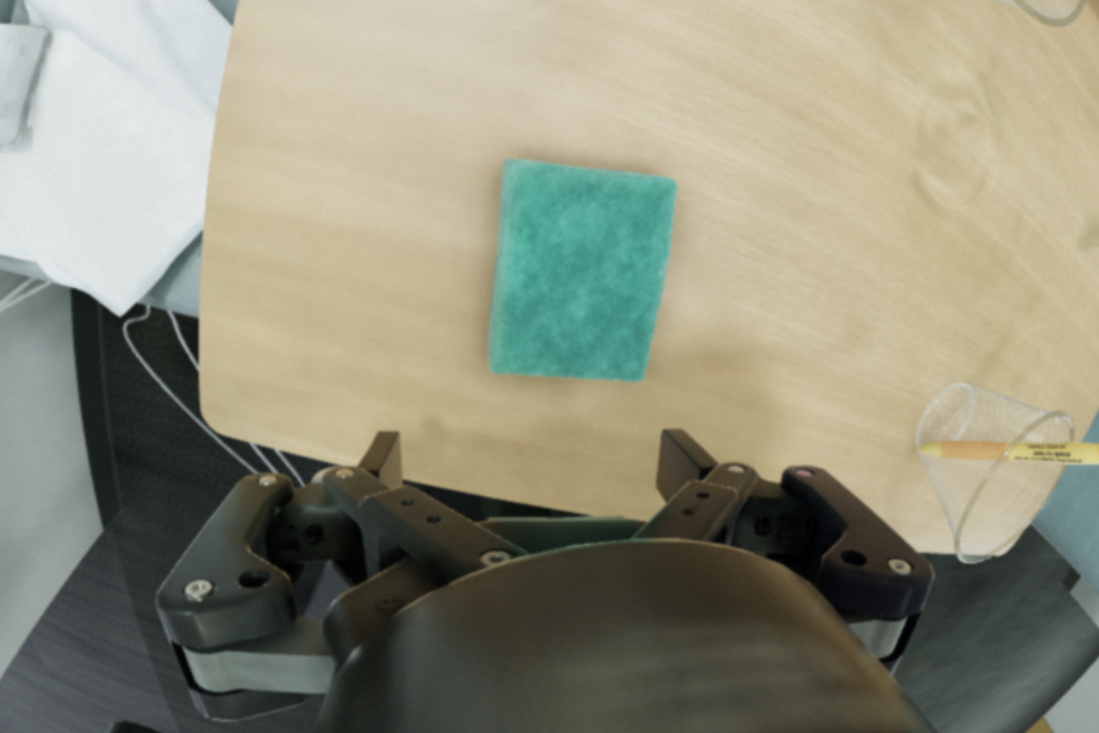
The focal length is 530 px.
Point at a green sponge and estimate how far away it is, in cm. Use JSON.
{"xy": [574, 221], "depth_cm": 17.4}
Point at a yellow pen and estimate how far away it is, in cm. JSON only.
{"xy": [1081, 455], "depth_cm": 14.8}
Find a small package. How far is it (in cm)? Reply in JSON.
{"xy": [15, 54], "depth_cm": 31.0}
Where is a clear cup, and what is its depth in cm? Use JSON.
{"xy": [965, 415], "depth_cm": 19.7}
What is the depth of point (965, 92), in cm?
15.3
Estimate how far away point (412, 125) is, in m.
0.176
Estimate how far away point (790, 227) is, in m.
0.190
